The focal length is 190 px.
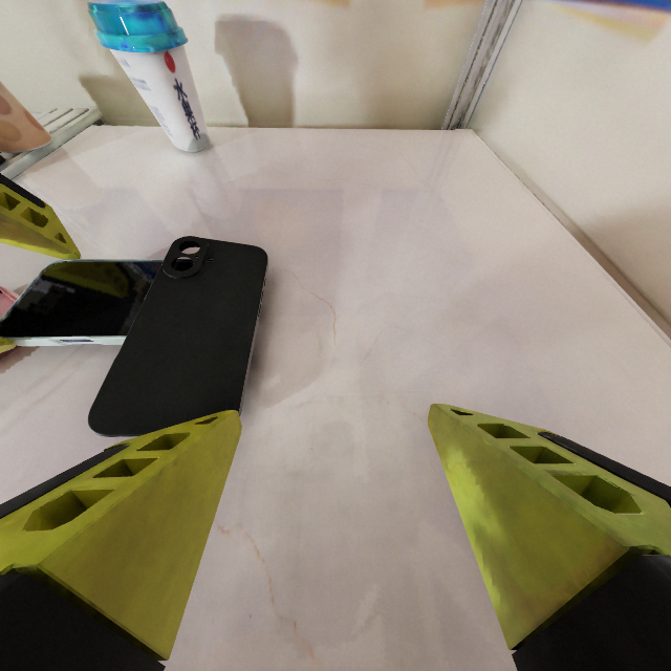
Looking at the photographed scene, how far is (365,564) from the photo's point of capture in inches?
3.90

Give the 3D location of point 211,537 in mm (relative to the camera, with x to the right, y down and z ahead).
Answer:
(-66, 107, 103)

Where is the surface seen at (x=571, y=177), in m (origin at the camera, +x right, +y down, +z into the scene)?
(0.289, -0.193, 0.237)

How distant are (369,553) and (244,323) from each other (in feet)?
0.502

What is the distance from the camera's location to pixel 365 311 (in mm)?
173

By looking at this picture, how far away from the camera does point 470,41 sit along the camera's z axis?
33.3 centimetres

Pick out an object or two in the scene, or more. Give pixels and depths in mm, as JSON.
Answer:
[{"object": "black phone case", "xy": [180, 338], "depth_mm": 127}, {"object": "white round container", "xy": [177, 105], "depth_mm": 264}, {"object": "pale blue phone case", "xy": [49, 342], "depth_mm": 132}]

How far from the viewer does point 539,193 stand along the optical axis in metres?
0.273

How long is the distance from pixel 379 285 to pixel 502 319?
11.2 cm

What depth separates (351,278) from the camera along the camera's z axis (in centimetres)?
19.1

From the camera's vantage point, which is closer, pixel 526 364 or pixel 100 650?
pixel 100 650

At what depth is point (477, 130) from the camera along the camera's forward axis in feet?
1.252

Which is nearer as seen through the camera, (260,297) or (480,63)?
(260,297)

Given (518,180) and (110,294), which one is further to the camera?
(518,180)

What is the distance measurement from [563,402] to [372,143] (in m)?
0.451

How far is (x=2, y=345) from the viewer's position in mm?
124

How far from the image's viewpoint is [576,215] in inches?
9.20

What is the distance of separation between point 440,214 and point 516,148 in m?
0.215
